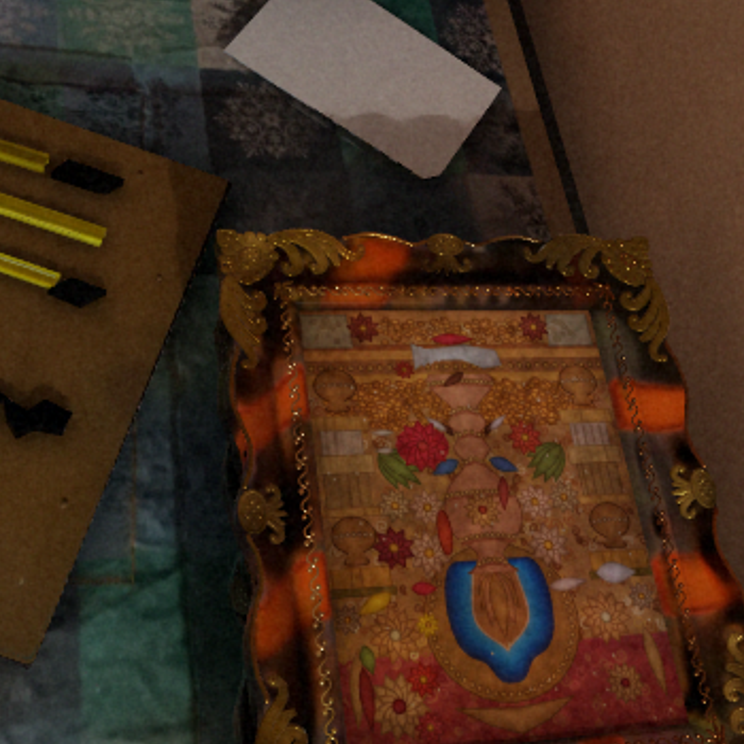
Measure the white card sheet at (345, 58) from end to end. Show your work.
Physical span: about 19.0 cm
Endpoints: (264, 4), (465, 137)
Span in the image = sqrt((465 - 264)^2 + (137 - 4)^2) = 241 px
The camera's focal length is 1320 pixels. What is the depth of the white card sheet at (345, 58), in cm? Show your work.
Distance = focal length * physical span / span in the image = 1320 * 19.0 / 241 = 104.1 cm
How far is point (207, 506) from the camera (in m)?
0.817
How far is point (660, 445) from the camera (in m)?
0.811
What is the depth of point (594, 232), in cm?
110.8
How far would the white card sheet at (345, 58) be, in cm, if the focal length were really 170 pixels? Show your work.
Distance = focal length * physical span / span in the image = 170 * 19.0 / 241 = 13.4 cm
